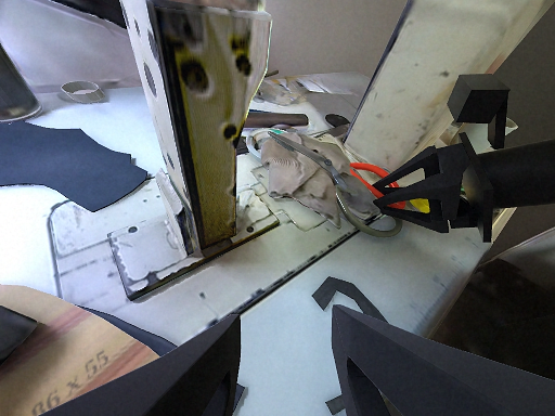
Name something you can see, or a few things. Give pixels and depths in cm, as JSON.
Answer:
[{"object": "dark grey curved strip", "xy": [362, 302], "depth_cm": 19.1}, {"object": "large shears", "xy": [363, 228], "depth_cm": 23.3}, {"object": "grey rag", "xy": [314, 180], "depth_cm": 24.6}, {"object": "hammer", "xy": [262, 117], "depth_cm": 33.5}]

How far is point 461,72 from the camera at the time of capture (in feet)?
0.689

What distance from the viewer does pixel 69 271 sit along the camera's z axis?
166 millimetres

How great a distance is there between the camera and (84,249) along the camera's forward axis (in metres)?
0.178

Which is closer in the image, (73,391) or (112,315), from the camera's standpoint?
(73,391)

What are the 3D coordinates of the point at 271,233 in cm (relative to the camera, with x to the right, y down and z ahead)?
(-0.6, 2.7, 22.3)

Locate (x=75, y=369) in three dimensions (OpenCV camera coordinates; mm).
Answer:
(-123, 99, 128)

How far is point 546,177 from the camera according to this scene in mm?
170

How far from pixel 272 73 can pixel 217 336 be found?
0.576 m

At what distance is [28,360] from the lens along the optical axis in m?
0.127

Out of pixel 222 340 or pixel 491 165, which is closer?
pixel 222 340

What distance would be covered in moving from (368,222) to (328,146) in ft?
0.379

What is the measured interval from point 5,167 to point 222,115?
260mm

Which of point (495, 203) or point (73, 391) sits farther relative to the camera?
point (495, 203)

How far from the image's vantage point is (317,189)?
0.244m

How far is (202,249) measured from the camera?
0.186 m

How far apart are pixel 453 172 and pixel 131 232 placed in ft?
0.991

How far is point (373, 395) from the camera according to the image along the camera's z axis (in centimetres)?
4.8
